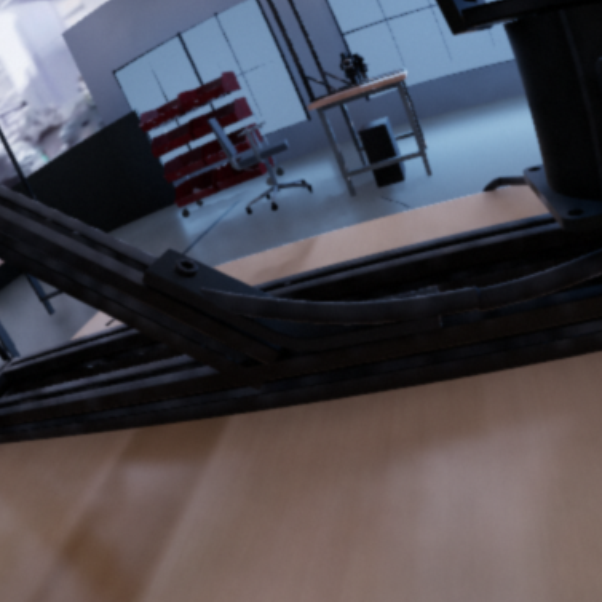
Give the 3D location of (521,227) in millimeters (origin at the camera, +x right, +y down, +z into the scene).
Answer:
(91, -32, 188)

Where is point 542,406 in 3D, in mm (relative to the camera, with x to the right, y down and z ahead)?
(68, 28, 124)

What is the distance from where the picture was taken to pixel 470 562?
9.1 centimetres

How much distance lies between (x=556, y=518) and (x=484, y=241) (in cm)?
11.8

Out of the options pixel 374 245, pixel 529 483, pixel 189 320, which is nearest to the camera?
pixel 529 483

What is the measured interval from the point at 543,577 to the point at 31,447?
0.771 feet

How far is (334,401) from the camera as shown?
0.538 feet

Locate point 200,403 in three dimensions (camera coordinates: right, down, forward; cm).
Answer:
(-3.9, 4.0, 18.4)

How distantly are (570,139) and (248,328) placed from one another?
11.7cm

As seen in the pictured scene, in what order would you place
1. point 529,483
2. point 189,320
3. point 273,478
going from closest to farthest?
point 529,483, point 273,478, point 189,320

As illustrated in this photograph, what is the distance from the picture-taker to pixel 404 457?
128mm

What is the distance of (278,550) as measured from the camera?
11.4 cm

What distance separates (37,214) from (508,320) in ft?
0.558

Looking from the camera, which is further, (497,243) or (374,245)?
(374,245)

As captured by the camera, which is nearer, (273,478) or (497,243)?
(273,478)

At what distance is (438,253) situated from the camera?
0.627 ft

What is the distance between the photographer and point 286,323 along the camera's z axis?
0.162m

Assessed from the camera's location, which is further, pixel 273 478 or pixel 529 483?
pixel 273 478

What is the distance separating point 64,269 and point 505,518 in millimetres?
165

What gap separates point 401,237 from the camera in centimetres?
28.0

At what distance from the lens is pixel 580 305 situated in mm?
128

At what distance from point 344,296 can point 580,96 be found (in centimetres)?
12.9

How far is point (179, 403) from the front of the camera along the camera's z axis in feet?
0.618
